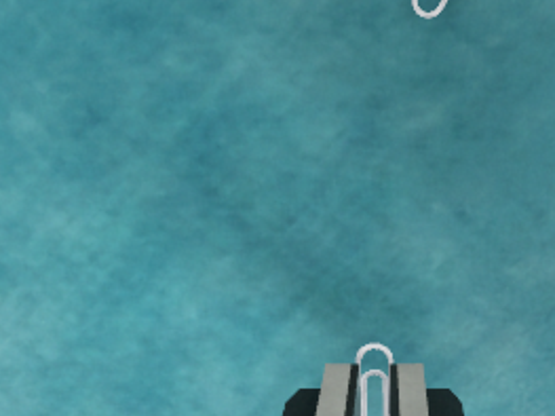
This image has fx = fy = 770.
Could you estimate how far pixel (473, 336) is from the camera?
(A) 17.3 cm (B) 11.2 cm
A
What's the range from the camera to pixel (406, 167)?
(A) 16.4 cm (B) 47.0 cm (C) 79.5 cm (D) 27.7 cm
A
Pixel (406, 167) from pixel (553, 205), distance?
3.3 cm
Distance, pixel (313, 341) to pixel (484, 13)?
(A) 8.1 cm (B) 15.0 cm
A
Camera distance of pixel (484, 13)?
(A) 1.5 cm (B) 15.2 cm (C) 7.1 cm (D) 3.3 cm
B
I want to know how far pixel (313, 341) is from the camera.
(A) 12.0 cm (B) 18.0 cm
B
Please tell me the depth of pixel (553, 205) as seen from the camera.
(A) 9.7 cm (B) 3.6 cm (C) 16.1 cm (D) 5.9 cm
C
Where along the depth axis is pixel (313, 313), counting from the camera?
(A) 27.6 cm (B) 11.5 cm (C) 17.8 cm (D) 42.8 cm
C
